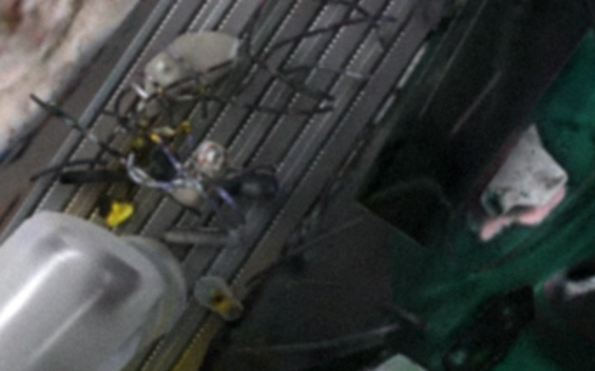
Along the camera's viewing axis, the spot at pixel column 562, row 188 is 1.090 meters out.
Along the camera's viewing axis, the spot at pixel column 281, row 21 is 1.130 meters out.
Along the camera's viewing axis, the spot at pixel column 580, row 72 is 1.095 meters out.
